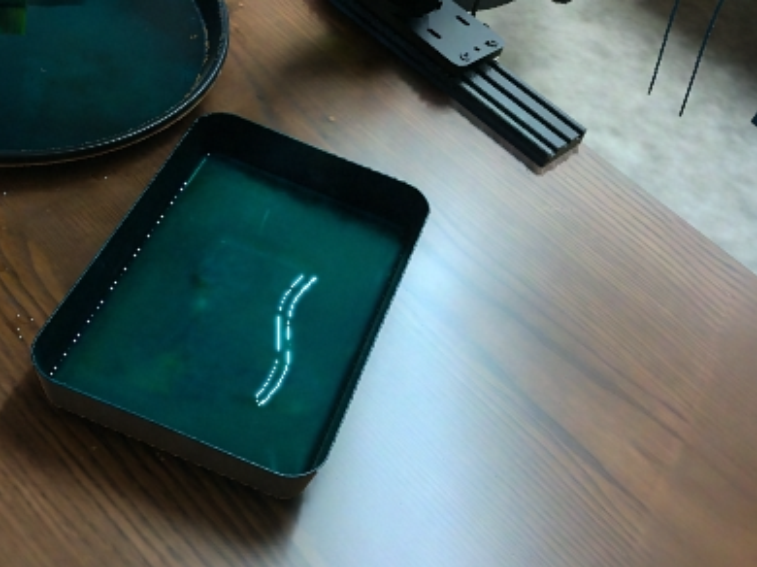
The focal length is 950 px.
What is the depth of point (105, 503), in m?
0.55
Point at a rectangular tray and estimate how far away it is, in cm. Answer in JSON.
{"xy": [263, 266], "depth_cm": 66.9}
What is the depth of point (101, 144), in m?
0.69
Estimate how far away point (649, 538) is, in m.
0.61
